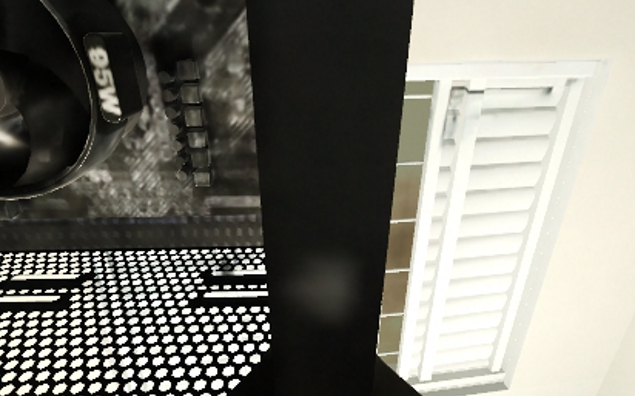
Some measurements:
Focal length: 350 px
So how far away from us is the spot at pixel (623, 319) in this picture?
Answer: 43.1 in
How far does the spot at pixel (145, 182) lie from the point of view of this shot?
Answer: 8.1 in
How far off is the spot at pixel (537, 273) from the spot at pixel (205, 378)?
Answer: 42.6 in
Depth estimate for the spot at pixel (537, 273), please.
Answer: 39.2 in
